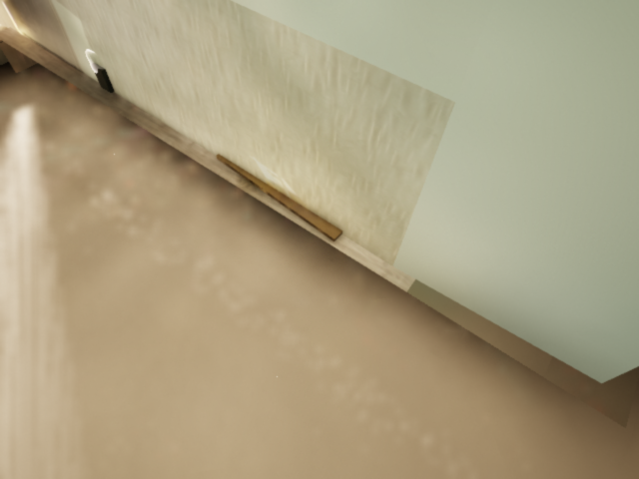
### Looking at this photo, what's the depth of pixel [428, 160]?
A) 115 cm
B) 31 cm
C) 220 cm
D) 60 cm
A) 115 cm

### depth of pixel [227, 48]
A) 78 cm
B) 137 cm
B) 137 cm

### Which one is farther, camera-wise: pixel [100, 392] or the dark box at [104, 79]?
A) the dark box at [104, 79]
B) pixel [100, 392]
A) the dark box at [104, 79]

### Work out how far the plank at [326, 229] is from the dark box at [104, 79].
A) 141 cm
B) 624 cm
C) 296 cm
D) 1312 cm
A) 141 cm

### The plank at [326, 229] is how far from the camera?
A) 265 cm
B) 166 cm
B) 166 cm

